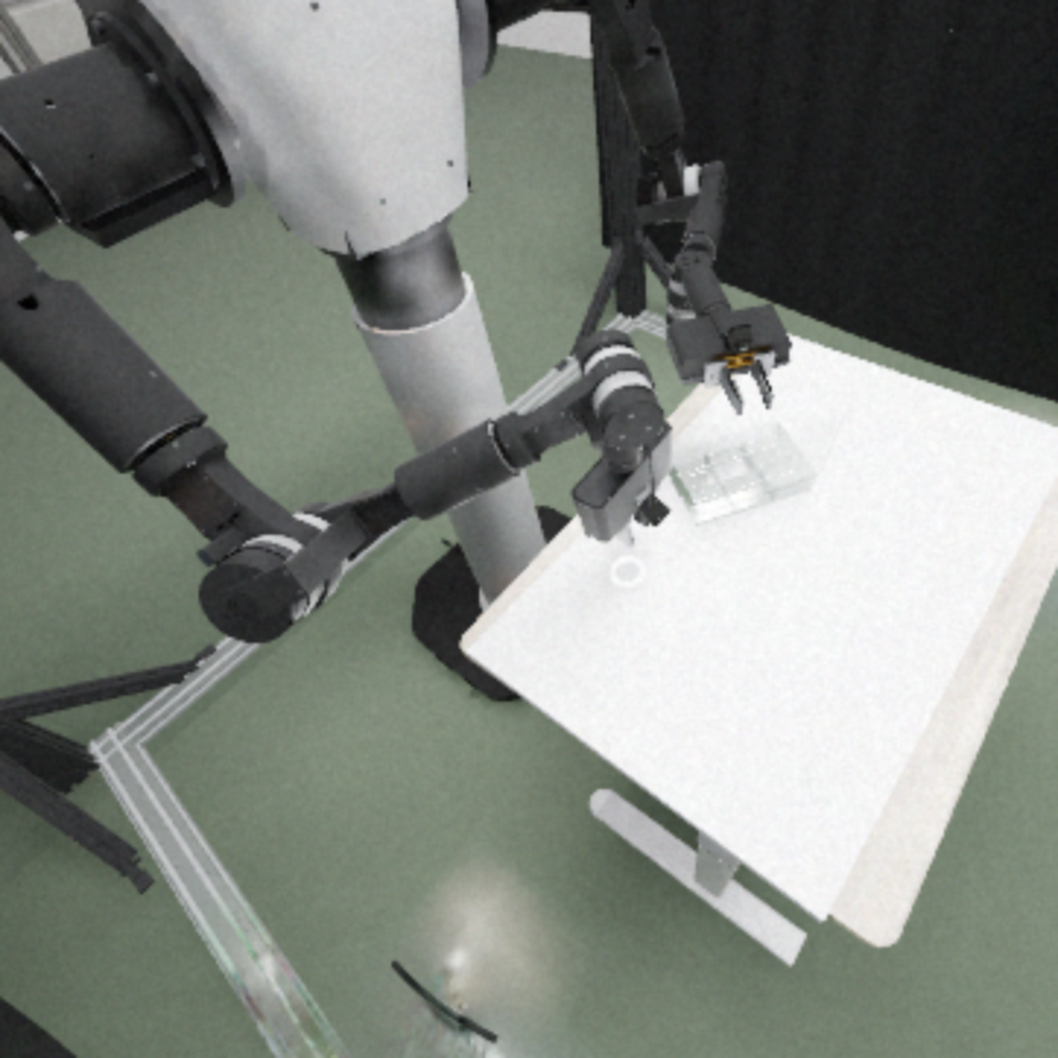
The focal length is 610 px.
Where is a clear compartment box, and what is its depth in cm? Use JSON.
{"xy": [743, 466], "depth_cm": 75.9}
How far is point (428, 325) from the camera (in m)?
0.84
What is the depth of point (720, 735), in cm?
70.2
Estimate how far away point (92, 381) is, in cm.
46.0
